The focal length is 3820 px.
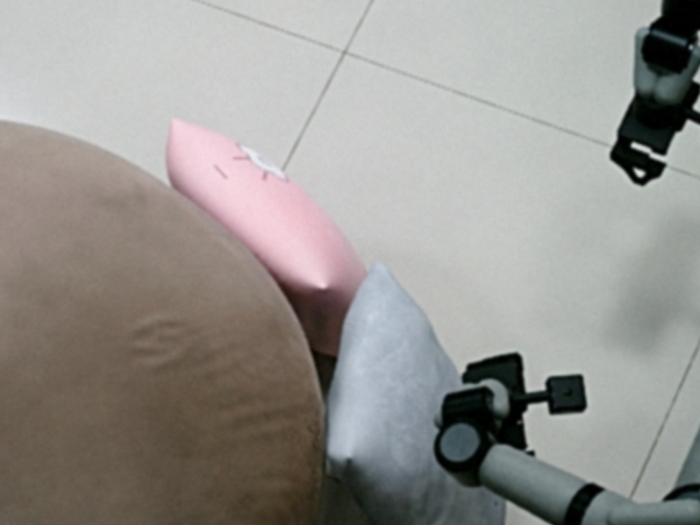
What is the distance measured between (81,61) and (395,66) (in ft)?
1.39

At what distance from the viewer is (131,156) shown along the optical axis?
5070mm

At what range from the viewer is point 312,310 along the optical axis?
4.63 metres

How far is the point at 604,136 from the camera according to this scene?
507.7 centimetres

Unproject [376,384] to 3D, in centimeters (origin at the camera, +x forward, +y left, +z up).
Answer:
(444.8, -3.0, -14.2)

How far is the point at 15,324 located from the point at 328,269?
0.39 meters

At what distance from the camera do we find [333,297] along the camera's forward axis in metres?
4.60

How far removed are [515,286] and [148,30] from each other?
0.64 metres

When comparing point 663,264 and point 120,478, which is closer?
point 120,478

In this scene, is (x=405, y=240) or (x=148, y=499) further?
(x=405, y=240)

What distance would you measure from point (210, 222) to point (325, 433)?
304 mm

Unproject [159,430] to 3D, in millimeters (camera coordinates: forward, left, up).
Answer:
(4378, 218, -192)

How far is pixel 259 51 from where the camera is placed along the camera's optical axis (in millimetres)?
5155

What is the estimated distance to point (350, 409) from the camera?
4428mm

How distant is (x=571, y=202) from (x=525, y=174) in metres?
0.07

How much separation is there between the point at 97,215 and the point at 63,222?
0.136 ft

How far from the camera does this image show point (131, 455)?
437.1 cm

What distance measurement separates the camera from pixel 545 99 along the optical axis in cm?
510.9

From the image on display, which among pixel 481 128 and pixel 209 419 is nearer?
pixel 209 419

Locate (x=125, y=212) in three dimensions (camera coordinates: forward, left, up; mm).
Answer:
(4525, 266, 59)

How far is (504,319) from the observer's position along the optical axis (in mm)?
4934
